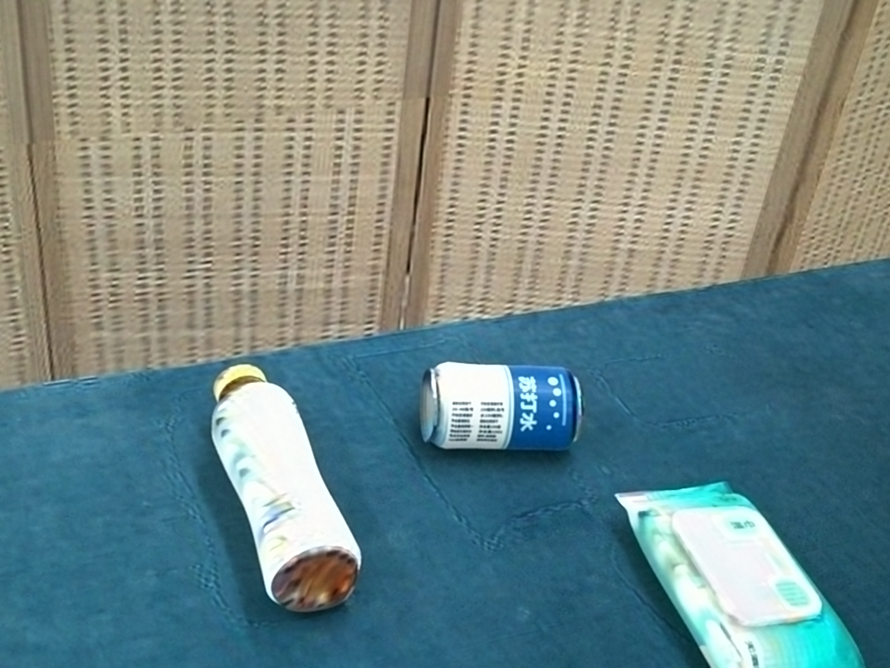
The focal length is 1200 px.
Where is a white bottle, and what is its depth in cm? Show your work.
Location: (271, 477)
Edge pixels: (245, 507), (322, 479)
Apparent size = sqrt((322 - 245)^2 + (507 - 479)^2) = 82 px
True size: about 5.7 cm
Depth = focal length * true size / apparent size = 1200 * 5.7 / 82 = 83.4 cm
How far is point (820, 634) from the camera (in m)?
0.78
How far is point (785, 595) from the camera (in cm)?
79.2
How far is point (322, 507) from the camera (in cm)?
80.1
